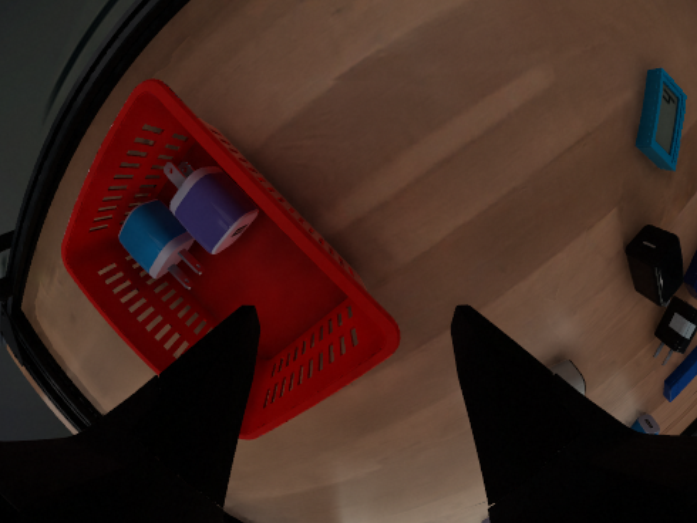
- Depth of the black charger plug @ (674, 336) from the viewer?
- Roughly 131 millimeters.
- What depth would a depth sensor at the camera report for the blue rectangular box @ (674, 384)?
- Somewhere near 160 millimeters.
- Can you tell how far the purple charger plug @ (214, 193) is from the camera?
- I'd estimate 119 millimeters.
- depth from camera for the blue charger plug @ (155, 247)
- I'd say 128 millimeters.
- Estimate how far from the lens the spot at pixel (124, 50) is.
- About 109 millimeters.
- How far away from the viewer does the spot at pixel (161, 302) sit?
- It's 147 millimeters away.
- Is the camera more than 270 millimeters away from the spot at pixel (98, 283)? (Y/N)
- N
